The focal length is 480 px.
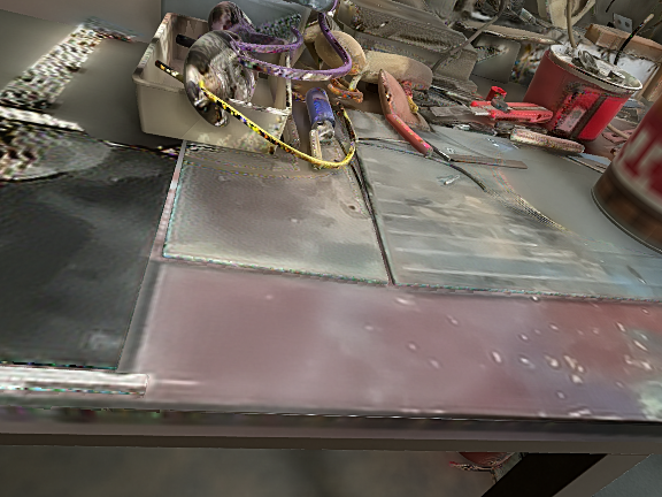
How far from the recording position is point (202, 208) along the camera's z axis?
0.340 meters

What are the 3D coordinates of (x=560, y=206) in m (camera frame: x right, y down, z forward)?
(0.240, -0.044, 0.486)

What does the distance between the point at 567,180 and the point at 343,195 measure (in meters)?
0.303

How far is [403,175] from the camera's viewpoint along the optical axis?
17.69 inches

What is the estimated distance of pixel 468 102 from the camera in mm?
624

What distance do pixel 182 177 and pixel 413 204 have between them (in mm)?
191

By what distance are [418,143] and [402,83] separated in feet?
0.381

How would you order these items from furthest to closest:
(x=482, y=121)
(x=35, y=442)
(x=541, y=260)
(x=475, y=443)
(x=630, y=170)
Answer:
(x=482, y=121), (x=630, y=170), (x=541, y=260), (x=475, y=443), (x=35, y=442)

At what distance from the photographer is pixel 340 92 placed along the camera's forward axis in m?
0.471

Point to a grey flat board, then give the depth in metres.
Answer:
(564,245), 0.429 metres

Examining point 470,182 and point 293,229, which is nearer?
point 293,229

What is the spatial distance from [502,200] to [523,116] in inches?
8.23

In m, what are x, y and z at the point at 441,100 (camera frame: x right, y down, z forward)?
(0.142, -0.189, 0.601)

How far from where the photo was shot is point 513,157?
0.549 metres

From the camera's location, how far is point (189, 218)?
329 mm

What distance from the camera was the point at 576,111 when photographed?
628 millimetres

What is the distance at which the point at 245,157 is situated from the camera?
40.3 centimetres

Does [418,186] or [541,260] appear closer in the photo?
[541,260]
